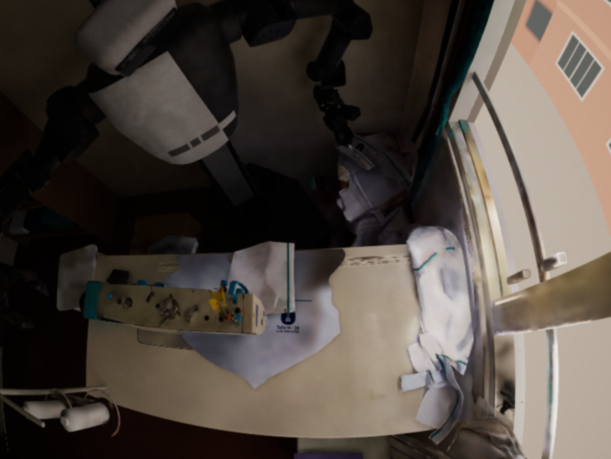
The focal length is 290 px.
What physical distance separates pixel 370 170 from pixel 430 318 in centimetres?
71.0

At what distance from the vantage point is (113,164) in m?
1.55

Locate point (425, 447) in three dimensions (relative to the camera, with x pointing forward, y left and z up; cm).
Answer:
(62.0, -34.7, -62.6)

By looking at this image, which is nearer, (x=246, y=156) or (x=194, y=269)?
(x=194, y=269)

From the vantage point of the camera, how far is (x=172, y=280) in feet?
2.78

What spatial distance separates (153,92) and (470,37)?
663mm

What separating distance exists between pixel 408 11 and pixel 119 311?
4.191 ft

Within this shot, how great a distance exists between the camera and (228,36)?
479 mm

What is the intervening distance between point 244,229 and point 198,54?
1.03 meters

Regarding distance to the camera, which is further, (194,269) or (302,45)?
(302,45)

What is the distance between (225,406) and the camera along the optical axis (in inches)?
27.26

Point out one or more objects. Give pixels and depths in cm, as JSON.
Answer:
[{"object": "hanging dark teal fabric", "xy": [471, 40], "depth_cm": 46.4}, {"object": "white garment panel", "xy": [249, 363], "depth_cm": 73.3}]

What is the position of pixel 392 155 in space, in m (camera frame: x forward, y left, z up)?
(1.251, -0.393, 0.336)

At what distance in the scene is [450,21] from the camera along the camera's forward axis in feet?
1.82

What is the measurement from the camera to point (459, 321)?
693mm

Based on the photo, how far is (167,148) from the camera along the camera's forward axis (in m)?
0.59

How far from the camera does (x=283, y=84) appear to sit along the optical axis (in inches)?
44.03

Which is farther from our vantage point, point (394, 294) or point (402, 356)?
point (394, 294)
